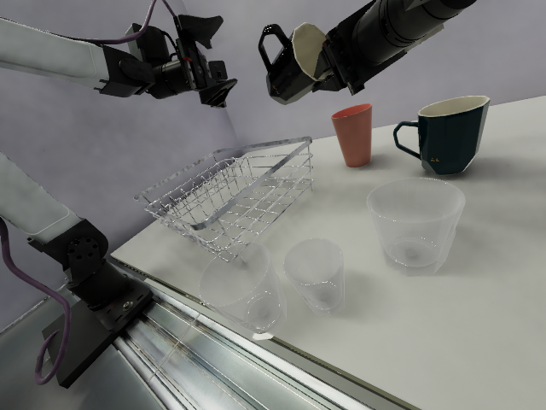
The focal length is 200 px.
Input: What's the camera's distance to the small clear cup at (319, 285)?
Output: 18.5 cm.
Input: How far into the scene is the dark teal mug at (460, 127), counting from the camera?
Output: 29.6 cm.
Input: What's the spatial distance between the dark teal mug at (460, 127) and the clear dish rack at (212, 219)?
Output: 38.6 cm.
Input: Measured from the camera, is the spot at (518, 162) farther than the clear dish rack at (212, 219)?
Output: Yes.
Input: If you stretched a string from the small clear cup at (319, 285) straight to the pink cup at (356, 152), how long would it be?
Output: 37.8 cm.
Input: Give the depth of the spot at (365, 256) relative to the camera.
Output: 27.6 cm.
